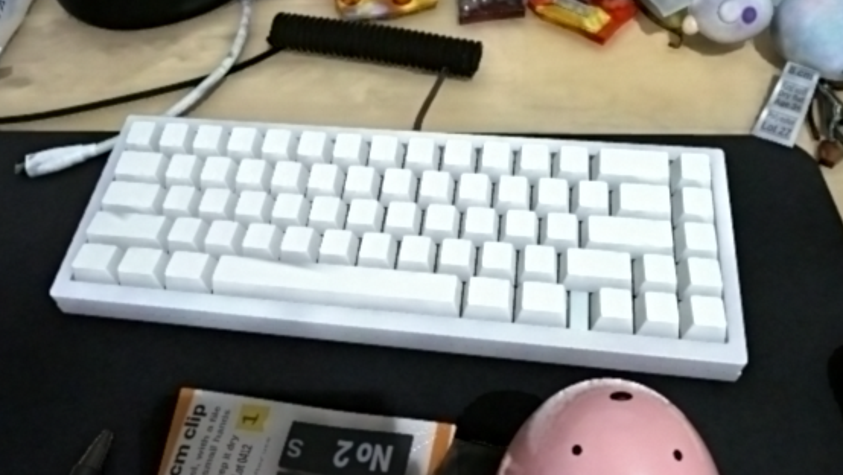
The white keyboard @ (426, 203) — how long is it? 12.3 inches
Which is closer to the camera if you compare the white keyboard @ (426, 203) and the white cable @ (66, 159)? The white keyboard
